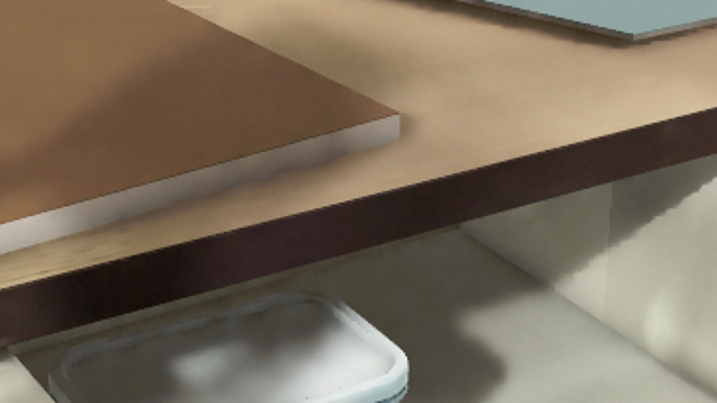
Depth-wise, of pixel (195, 244) and pixel (254, 380), the nearer is pixel (195, 244).
In camera coordinates, pixel (415, 59) has a depth of 78.5 cm.
Comparing pixel (96, 180) with pixel (562, 36), the nearer to the camera is pixel (96, 180).
